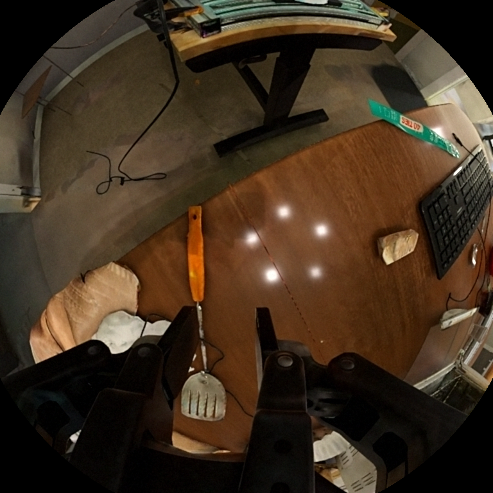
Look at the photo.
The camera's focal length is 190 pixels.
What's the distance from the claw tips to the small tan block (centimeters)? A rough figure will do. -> About 22cm.
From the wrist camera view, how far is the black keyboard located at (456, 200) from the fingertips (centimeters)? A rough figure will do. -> About 42cm.
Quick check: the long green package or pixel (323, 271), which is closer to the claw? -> It's pixel (323, 271).
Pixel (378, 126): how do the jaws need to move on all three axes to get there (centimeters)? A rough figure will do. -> 20cm right, 20cm up and 13cm forward to reach pixel (378, 126).
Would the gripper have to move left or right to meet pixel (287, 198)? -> Right.
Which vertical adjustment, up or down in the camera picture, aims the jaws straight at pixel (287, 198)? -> Up, in the image.
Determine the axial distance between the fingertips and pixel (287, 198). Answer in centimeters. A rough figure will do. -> 12cm forward.
